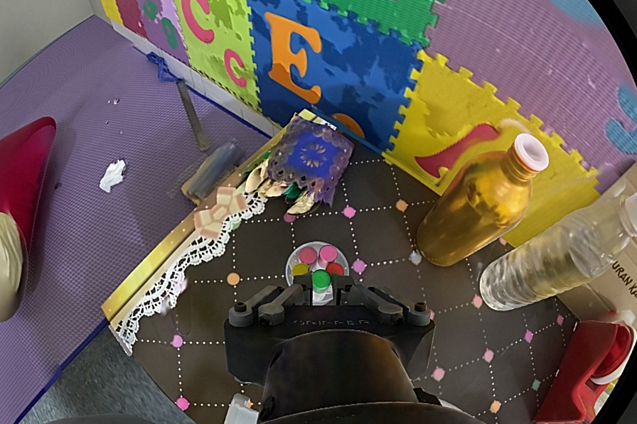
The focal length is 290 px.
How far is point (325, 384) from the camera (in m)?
0.059
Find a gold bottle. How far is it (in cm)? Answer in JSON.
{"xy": [495, 180], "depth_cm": 19.8}
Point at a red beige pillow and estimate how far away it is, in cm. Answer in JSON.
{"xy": [19, 185], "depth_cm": 54.0}
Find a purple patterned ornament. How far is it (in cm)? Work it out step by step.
Position in the image: (288, 167)
Endpoints: (265, 150), (339, 184)
Size in pixels = √((339 − 265)² + (184 − 150)²) = 81 px
Actual size ≈ 10.8 cm
Depth = focal length × actual size ÷ size in pixels = 290 × 10.8 ÷ 81 = 38.7 cm
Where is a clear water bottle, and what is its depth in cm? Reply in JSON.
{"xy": [598, 248], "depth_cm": 14.3}
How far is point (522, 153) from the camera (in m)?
0.173
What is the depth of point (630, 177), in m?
0.167
